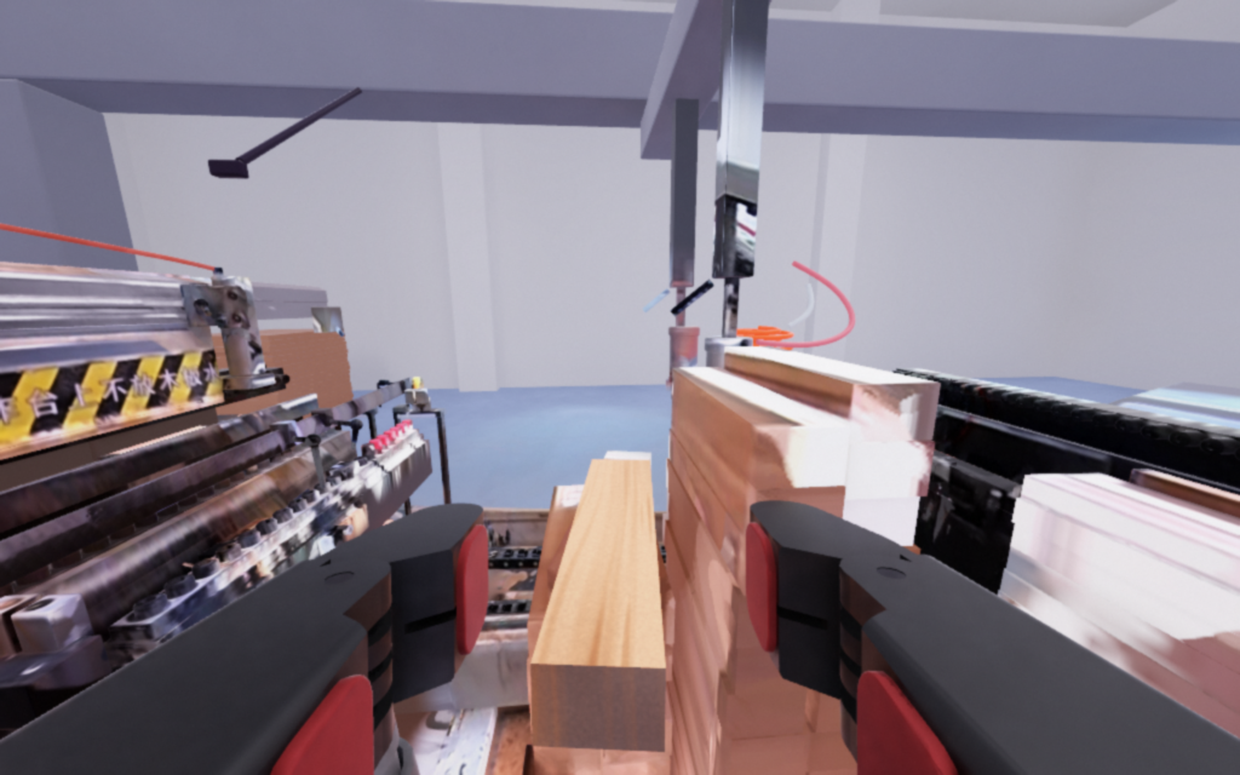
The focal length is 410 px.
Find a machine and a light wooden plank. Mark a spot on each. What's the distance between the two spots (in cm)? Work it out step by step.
Machine: pixel (24, 503), depth ~ 45.4 cm
Light wooden plank: pixel (623, 648), depth ~ 13.3 cm
Offset across the image ~ 66.3 cm
Depth offset = 45.4 - 13.3 = 32.1 cm
Total distance = sqrt(offset across the image**2 + depth offset**2) = sqrt(66.3**2 + 32.1**2) = 73.7 cm
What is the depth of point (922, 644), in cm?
7.0
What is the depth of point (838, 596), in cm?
10.8
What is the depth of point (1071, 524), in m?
0.393
